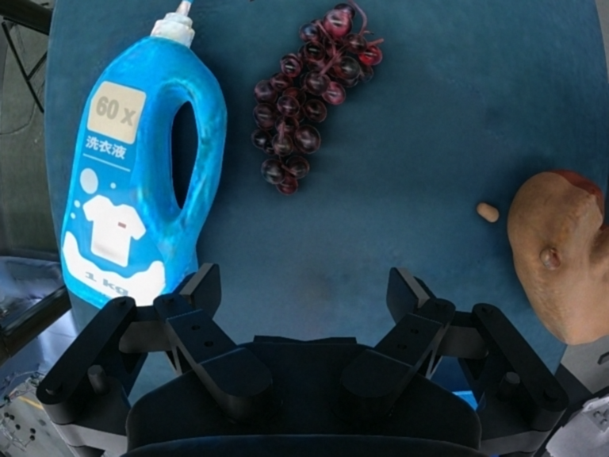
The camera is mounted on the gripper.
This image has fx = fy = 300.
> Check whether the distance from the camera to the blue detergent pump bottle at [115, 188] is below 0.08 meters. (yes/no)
No.
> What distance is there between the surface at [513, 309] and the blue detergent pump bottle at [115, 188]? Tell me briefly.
It comes to 0.426 meters.
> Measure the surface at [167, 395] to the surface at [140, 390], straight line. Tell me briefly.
Just about 0.363 meters.
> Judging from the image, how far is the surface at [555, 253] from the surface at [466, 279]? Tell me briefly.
0.112 meters or so.
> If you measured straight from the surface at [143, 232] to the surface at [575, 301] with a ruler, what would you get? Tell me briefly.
Roughly 0.367 meters.
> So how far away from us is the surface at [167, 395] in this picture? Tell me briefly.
I'd say 0.058 meters.
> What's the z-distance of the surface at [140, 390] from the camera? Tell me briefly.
It's about 0.317 meters away.
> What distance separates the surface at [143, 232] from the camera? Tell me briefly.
Looks like 0.192 meters.
